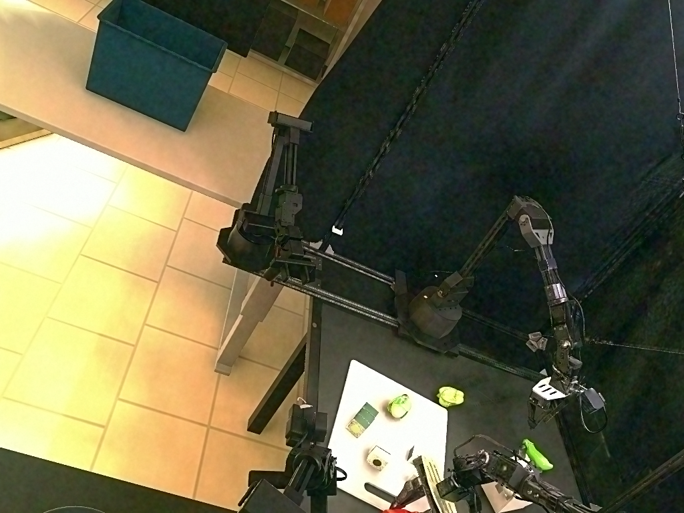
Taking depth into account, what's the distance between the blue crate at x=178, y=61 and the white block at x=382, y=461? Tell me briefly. About 4.1ft apart.
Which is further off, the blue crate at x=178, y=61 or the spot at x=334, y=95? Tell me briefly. The blue crate at x=178, y=61.
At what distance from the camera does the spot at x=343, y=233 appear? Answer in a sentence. The spot at x=343, y=233 sits about 5.8ft away.
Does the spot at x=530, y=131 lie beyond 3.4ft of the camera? Yes.
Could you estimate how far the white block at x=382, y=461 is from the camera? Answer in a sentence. It's roughly 4.3ft from the lens.
